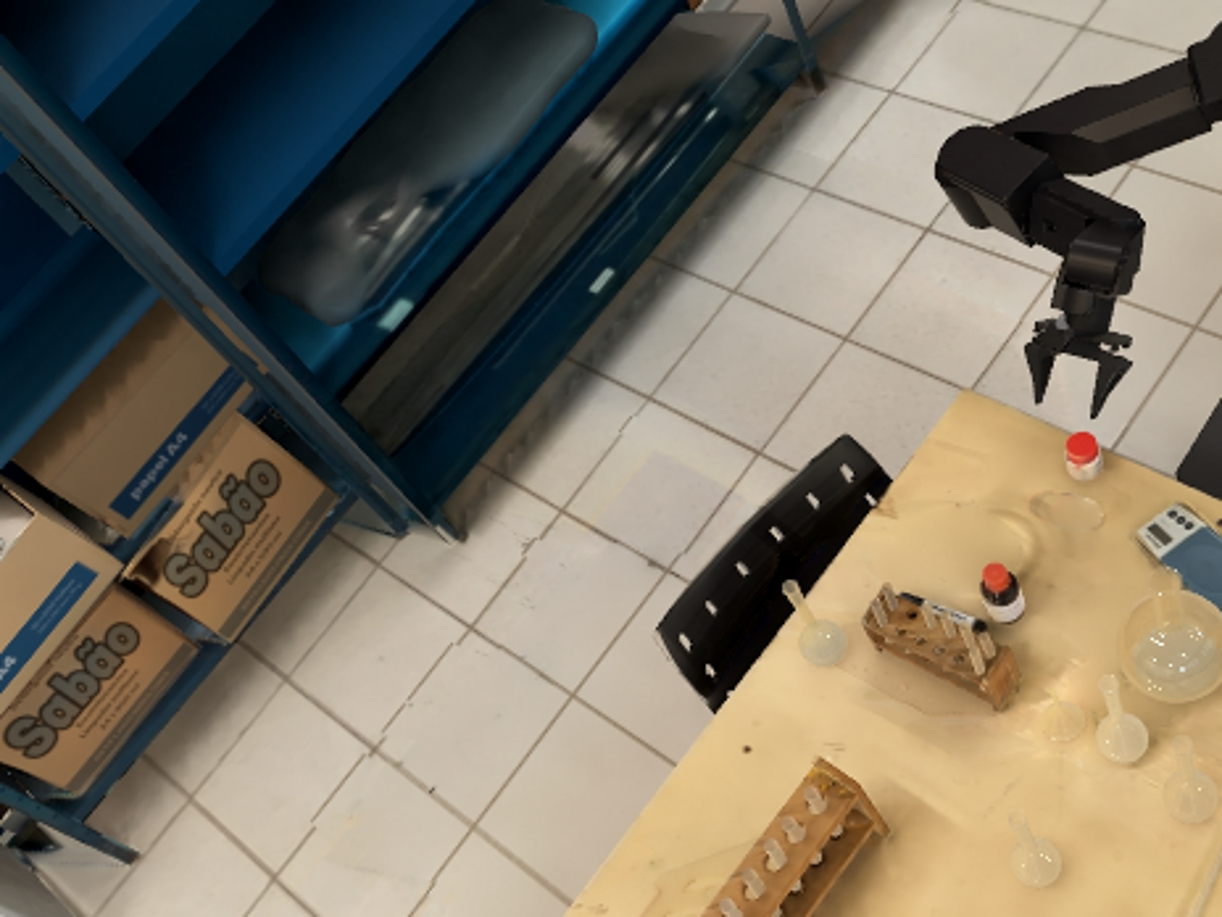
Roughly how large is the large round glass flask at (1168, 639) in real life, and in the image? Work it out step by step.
Real size ~ 12.5 cm
Edges: (1132, 606), (1217, 685)
Apparent size = sqrt((1217 - 1132)**2 + (685 - 606)**2) = 116 px
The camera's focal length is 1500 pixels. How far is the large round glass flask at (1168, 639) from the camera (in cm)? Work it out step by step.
Depth = focal length * real size / apparent size = 1500 * 12.5 / 116 = 161.6 cm
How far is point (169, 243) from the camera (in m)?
2.42
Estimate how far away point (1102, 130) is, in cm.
186.9
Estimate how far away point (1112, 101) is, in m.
1.87
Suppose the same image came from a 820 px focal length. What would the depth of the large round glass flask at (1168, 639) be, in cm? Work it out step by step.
Depth = focal length * real size / apparent size = 820 * 12.5 / 116 = 88.4 cm
